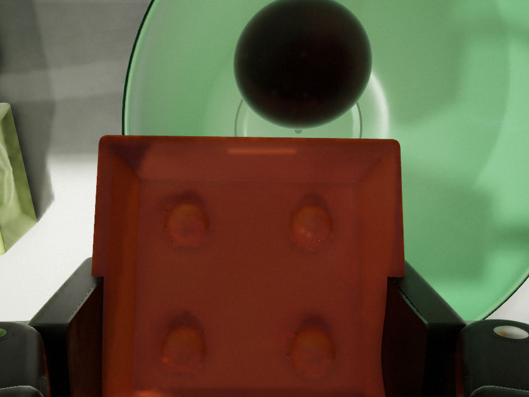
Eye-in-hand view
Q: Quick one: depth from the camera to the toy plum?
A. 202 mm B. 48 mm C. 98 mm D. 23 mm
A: A
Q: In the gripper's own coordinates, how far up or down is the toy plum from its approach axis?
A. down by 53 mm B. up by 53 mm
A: B
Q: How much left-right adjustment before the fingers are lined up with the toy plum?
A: right by 17 mm
